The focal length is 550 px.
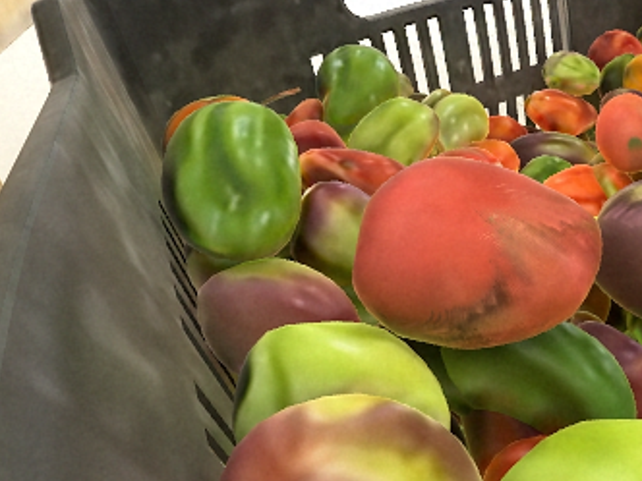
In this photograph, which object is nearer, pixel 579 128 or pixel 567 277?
pixel 567 277

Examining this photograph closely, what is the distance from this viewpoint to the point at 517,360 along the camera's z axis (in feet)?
0.40

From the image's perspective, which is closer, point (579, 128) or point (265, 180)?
point (265, 180)

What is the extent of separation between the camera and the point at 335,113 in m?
0.25

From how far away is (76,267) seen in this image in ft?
0.27

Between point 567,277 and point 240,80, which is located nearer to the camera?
point 567,277

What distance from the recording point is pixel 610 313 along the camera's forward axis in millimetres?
169

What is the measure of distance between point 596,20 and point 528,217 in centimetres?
29.9

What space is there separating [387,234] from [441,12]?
223 millimetres

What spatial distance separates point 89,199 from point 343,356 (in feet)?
0.20

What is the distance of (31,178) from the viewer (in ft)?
0.27

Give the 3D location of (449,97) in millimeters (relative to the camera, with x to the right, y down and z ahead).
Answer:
(69, -77, 282)

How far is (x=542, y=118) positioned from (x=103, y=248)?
27.3cm

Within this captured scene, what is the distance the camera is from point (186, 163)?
0.17 m

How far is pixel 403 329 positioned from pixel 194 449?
0.06 metres

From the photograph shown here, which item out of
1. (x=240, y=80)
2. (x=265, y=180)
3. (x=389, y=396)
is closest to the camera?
(x=389, y=396)

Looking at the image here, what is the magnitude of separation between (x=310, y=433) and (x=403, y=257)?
0.04 meters

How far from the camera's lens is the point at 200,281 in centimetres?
17.7

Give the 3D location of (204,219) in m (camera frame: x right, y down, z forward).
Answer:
(-0.035, -0.007, 0.164)

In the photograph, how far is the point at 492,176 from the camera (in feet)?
0.39

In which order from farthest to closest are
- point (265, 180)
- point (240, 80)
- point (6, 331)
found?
point (240, 80), point (265, 180), point (6, 331)

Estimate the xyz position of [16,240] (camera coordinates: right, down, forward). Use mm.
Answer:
(-41, 0, 66)

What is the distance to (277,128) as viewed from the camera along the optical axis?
0.18m
